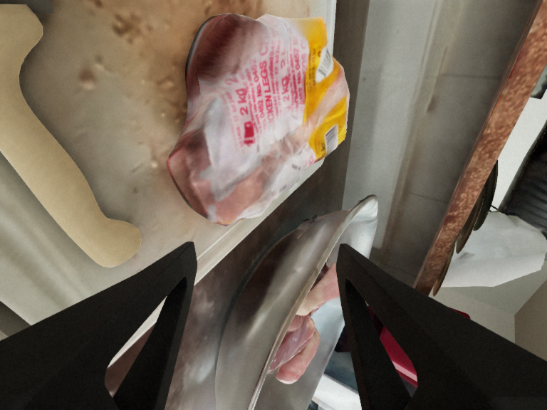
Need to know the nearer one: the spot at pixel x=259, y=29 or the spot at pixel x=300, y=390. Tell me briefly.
The spot at pixel x=259, y=29.
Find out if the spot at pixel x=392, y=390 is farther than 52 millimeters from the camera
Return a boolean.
true
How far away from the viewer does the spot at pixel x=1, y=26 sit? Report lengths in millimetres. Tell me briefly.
The depth is 102 millimeters.
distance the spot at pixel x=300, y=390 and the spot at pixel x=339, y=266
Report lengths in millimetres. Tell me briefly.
About 602 millimeters apart.
